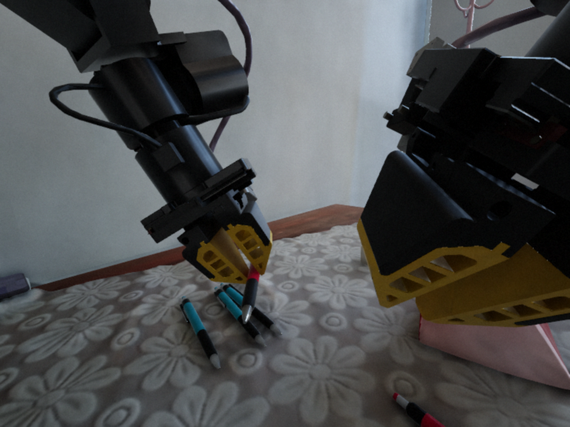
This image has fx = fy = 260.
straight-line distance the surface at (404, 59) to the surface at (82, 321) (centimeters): 159.4
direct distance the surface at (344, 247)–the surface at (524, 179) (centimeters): 134.8
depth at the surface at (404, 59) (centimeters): 131.4
